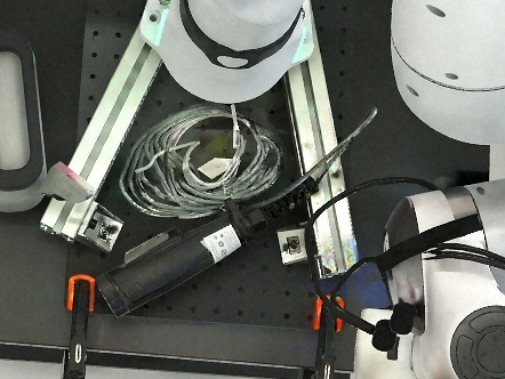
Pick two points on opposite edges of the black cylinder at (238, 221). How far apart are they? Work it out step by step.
True size ≈ 25.3 cm
Edges: (102, 295), (315, 181)
Size in pixels = √((315 − 102)² + (295 − 181)²) = 242 px
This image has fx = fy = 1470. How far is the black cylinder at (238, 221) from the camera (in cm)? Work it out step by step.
Distance from the camera = focal length × true size / size in pixels = 1470 × 25.3 / 242 = 153.7 cm
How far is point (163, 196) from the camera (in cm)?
159.3
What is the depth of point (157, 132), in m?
1.601
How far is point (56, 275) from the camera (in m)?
1.589
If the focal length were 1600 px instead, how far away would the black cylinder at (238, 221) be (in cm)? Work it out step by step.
Distance from the camera = focal length × true size / size in pixels = 1600 × 25.3 / 242 = 167.3 cm
